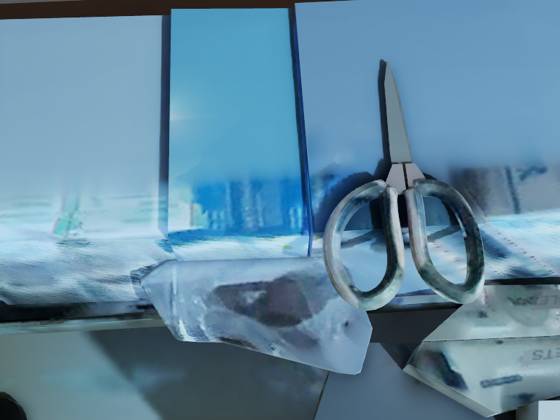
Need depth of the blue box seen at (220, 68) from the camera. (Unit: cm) 52.3 cm.
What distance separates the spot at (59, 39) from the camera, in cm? 54.7 cm.
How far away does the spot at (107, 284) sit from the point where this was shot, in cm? 56.7 cm.
